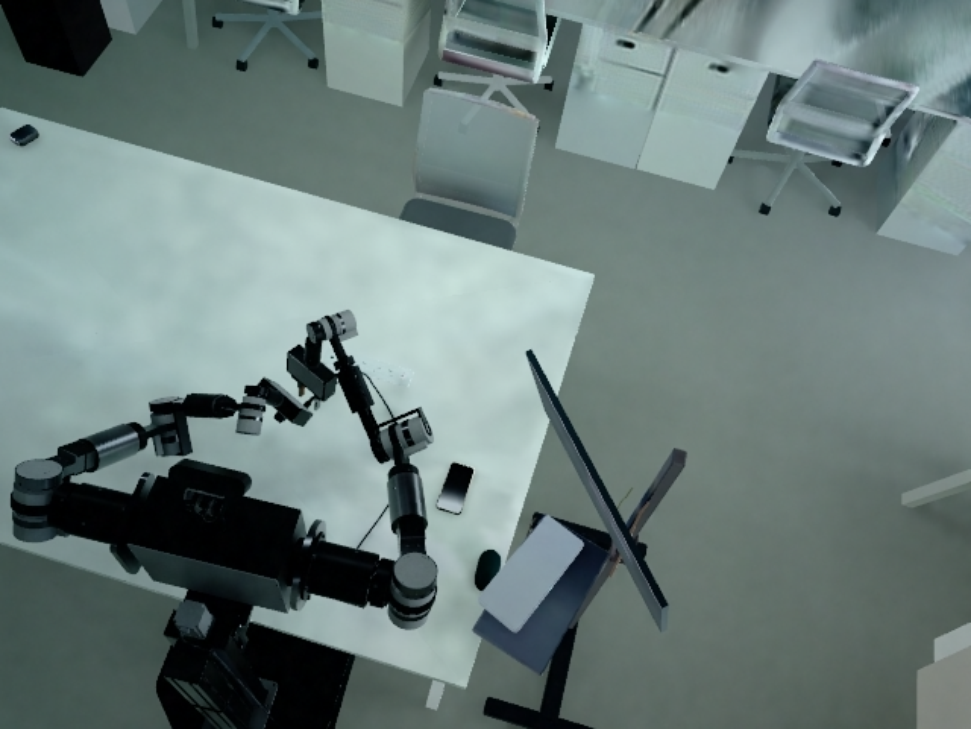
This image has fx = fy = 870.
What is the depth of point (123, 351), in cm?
262.2
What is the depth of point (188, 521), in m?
1.871
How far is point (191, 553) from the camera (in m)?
1.836
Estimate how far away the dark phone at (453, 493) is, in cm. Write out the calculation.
True size ≈ 14.6 cm
Endpoints: (447, 511), (463, 465)
Apparent size = √((463 - 447)² + (511 - 465)²) = 49 px
Distance = focal length × true size / apparent size = 870 × 14.6 / 49 = 259.2 cm
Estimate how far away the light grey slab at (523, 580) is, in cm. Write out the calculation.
True size ≈ 29.9 cm
Endpoints: (495, 617), (564, 528)
Apparent size = √((564 - 495)² + (617 - 528)²) = 113 px
Distance = focal length × true size / apparent size = 870 × 29.9 / 113 = 230.2 cm
